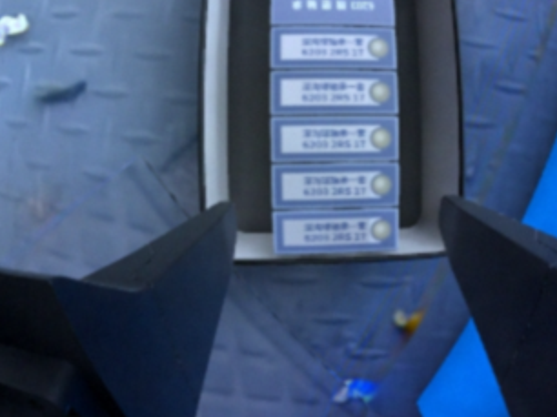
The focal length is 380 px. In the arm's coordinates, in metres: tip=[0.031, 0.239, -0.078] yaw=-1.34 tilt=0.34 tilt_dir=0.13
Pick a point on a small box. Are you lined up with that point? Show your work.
Small box: pixel (332, 175)
Where the gripper would land: (332, 205)
Error right in the image ~ 0.000 m
Error up in the image ~ 0.010 m
Image right, in the arm's axes = (cos(yaw), sin(yaw)) = (cos(-1.34), sin(-1.34)) = (0.229, -0.973)
Image up, in the arm's axes = (-sin(yaw), cos(yaw)) = (0.973, 0.229)
Move = error right * image right + error up * image up = 0.000 * (0.229, -0.973) + 0.010 * (0.973, 0.229) = (0.010, 0.002) m
Goal = tip + move = (0.031, 0.239) + (0.010, 0.002) = (0.041, 0.241) m
Length of the move = sqrt(0.010**2 + 0.002**2) = 0.010 m
Lined up (within 0.02 m)? 0.010 < 0.02, so yes
